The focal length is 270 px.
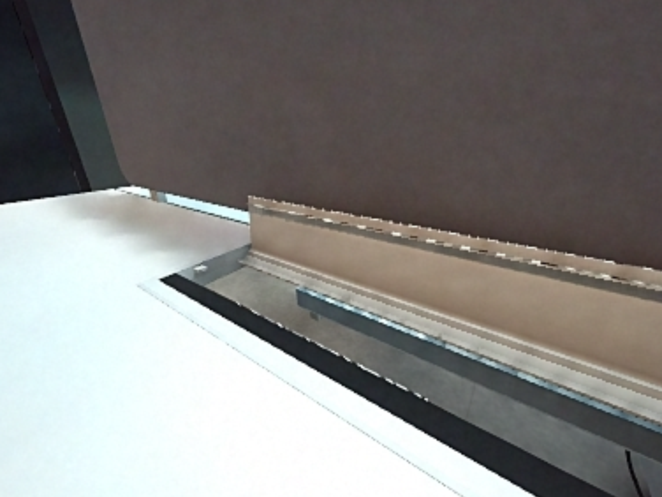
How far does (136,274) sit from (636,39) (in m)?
0.370

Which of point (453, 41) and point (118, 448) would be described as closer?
point (118, 448)

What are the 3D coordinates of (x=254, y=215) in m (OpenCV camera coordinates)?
(-0.080, -0.035, 0.294)

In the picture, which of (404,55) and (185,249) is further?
(185,249)

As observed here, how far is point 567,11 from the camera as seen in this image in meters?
0.139

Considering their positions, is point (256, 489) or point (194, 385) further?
point (194, 385)

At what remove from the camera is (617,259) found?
0.527 feet

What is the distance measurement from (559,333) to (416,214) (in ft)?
0.398

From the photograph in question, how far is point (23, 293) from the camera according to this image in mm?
226

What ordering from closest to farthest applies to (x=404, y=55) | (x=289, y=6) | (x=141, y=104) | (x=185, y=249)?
(x=404, y=55) < (x=289, y=6) < (x=185, y=249) < (x=141, y=104)

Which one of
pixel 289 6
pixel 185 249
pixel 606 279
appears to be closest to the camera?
pixel 606 279

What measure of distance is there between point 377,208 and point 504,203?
0.098 m

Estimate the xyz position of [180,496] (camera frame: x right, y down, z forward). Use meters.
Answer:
(-0.052, 0.086, 0.099)

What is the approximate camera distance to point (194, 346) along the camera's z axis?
166 mm

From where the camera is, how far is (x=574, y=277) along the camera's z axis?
0.147m

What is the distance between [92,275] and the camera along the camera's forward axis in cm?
25.1

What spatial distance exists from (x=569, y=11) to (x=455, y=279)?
0.160 metres

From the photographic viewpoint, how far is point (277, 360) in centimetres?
15.2

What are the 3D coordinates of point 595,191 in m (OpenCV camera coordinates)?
(0.157, -0.034, 0.156)

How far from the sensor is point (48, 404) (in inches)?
5.28

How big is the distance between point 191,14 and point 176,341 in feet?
1.120

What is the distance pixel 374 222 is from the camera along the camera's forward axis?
8.33 inches
